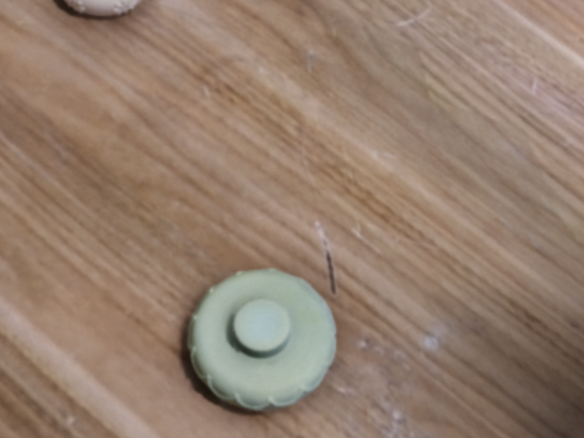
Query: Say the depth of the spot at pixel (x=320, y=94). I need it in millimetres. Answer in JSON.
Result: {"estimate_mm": 826}
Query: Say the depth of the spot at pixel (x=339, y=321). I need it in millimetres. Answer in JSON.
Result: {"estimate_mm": 774}
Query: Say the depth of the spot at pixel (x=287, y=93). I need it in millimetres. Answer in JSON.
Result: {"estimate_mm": 826}
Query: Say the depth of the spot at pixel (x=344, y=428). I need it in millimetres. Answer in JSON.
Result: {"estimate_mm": 752}
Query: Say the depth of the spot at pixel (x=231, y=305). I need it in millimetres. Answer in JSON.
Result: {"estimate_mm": 758}
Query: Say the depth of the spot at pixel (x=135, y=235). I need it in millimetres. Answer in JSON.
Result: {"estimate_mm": 793}
